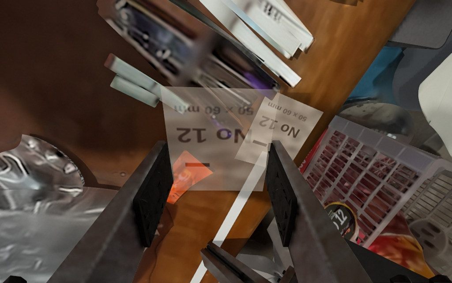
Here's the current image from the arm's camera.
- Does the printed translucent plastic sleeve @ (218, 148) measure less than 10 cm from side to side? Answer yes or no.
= Yes
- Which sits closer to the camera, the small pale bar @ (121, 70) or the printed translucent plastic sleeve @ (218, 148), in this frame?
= printed translucent plastic sleeve
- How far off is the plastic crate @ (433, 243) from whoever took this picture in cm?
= 54.6
